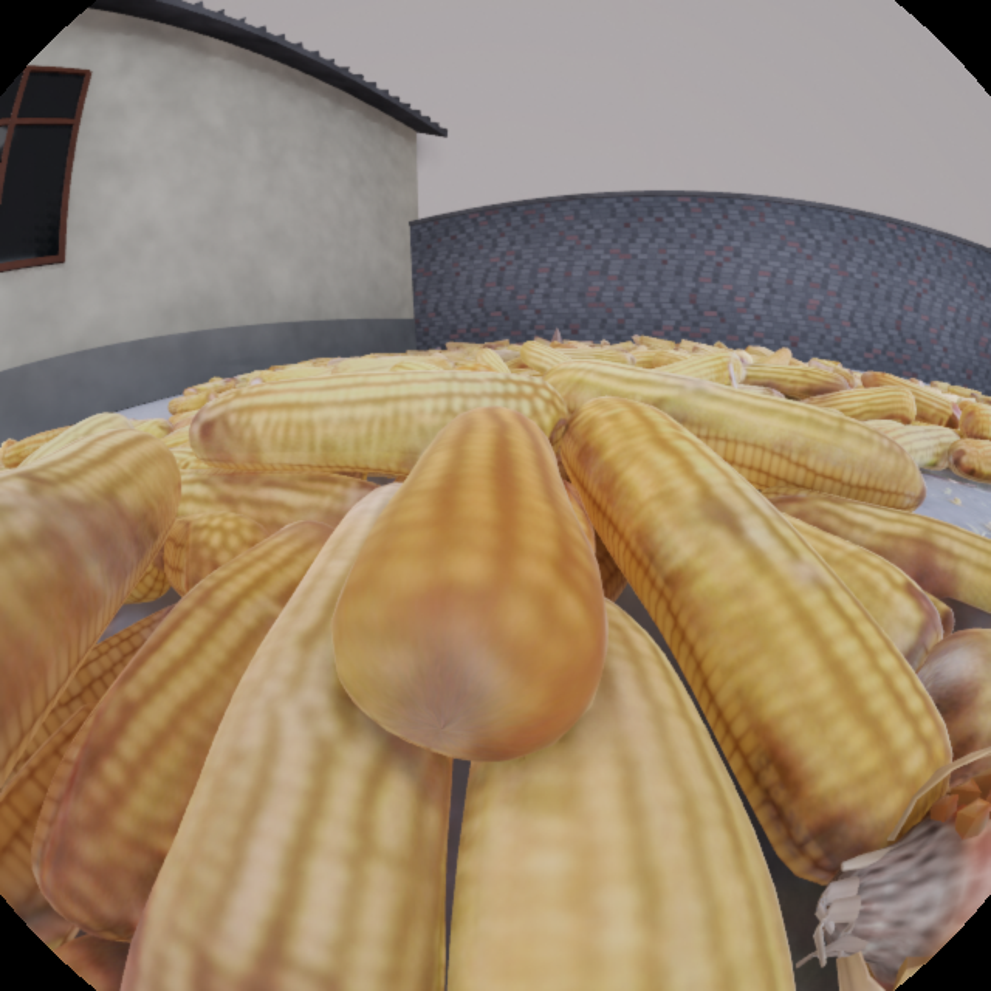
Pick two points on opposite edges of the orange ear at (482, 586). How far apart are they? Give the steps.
True size ≈ 3.9 cm
Edge pixels: (370, 530), (606, 648)
Apparent size = √((606 - 370)² + (648 - 530)²) = 264 px
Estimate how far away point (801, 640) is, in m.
0.068
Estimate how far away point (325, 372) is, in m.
0.624
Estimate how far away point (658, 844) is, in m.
0.039
